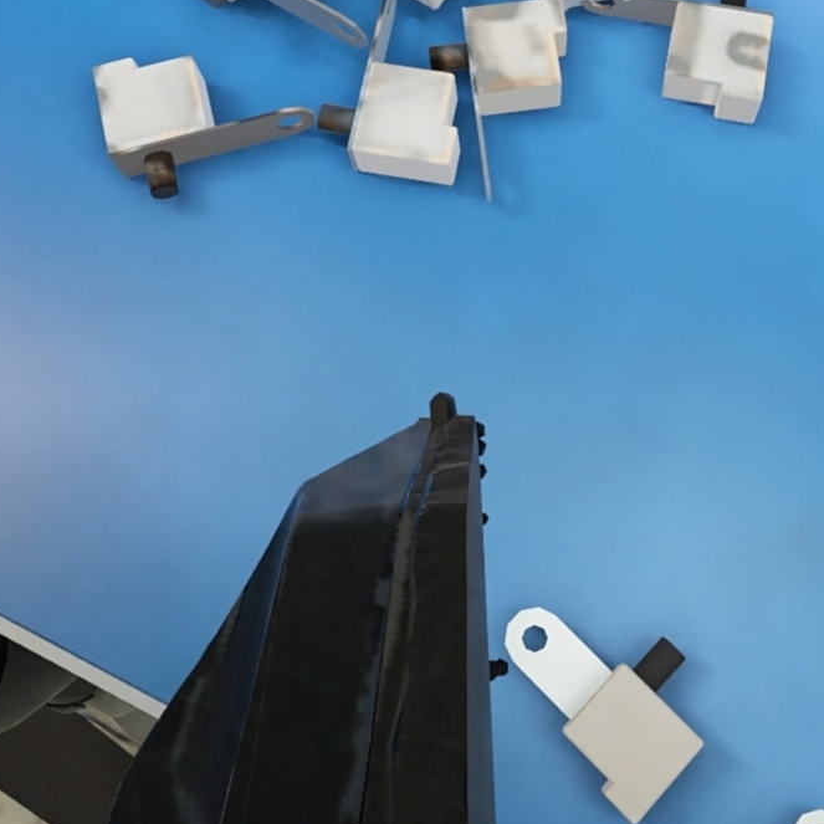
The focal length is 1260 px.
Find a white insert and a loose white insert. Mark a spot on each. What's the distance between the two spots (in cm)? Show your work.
White insert: pixel (638, 731), depth ≈ 19.2 cm
Loose white insert: pixel (403, 108), depth ≈ 22.8 cm
Offset in the image plane ≈ 10.6 cm
Depth offset = 22.8 − 19.2 = 3.6 cm
Distance = √(offset in the image plane² + depth offset²) = √(10.6² + 3.6²) = 11.2 cm
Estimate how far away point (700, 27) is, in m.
0.234
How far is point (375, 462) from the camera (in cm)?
8.9
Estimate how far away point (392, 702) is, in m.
0.062
